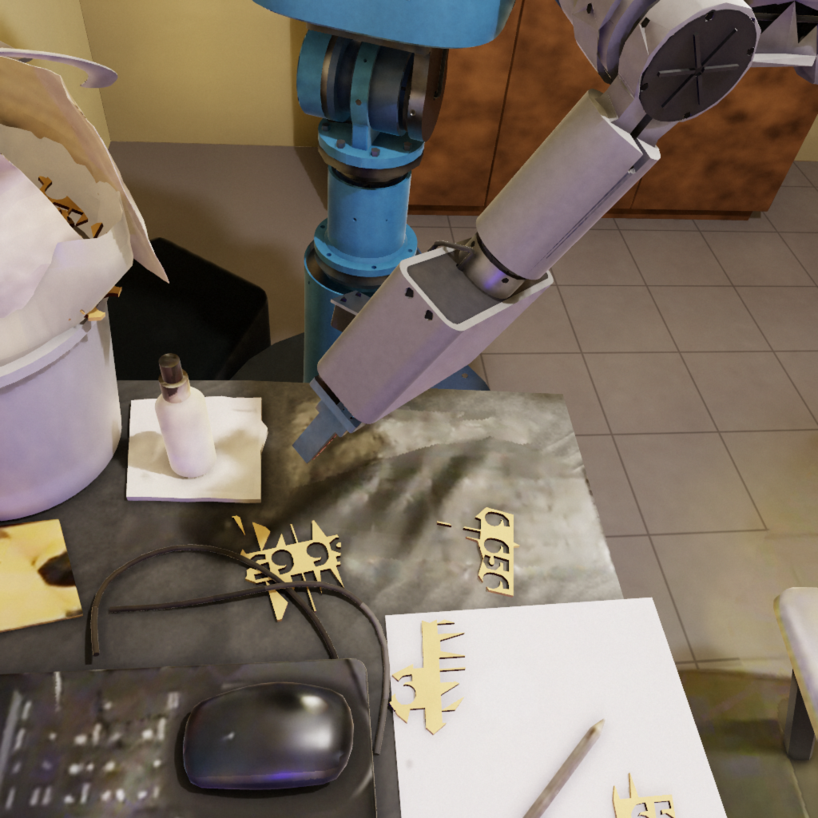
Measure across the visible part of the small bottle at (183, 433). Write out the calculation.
Physical span ~ 3.5 cm
Endpoints: (163, 438), (210, 428)
Apparent span = sqrt((210 - 163)**2 + (438 - 428)**2) = 48 px
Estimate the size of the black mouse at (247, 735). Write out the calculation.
Physical span ~ 9.7 cm
Endpoints: (184, 735), (352, 735)
Apparent span = 352 - 184 = 168 px
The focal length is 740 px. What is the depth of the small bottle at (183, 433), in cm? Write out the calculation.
Depth = focal length * physical span / apparent span = 740 * 3.5 / 48 = 54.0 cm
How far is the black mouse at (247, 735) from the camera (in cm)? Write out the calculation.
Depth = focal length * physical span / apparent span = 740 * 9.7 / 168 = 42.7 cm
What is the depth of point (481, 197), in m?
2.163
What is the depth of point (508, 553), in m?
0.574
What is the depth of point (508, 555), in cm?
56.9
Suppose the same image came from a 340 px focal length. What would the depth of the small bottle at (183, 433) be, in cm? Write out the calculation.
Depth = focal length * physical span / apparent span = 340 * 3.5 / 48 = 24.8 cm
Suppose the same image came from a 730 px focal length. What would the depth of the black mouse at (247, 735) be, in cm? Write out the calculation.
Depth = focal length * physical span / apparent span = 730 * 9.7 / 168 = 42.1 cm
